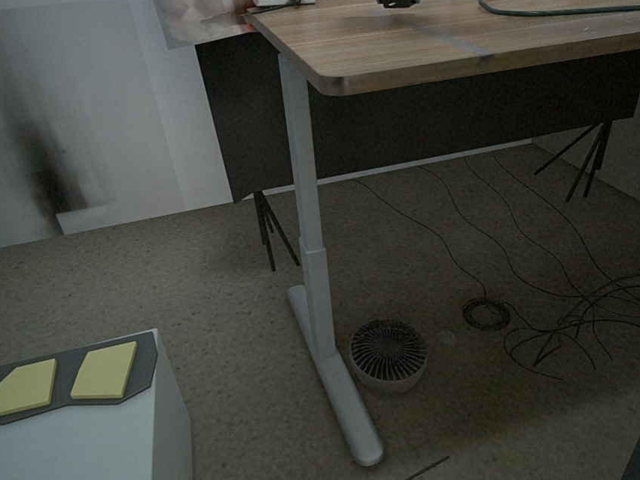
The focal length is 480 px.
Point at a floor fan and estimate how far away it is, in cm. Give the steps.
Position in the image: (390, 352)
Edge pixels: (360, 327), (415, 382)
Apparent size = √((415 - 360)² + (382 - 327)²) = 78 px
Real size ≈ 20.9 cm
Distance from the camera = focal length · real size / apparent size = 480 · 20.9 / 78 = 128.6 cm
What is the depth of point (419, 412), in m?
1.19
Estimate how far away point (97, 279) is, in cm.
177.6
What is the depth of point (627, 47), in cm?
66.9
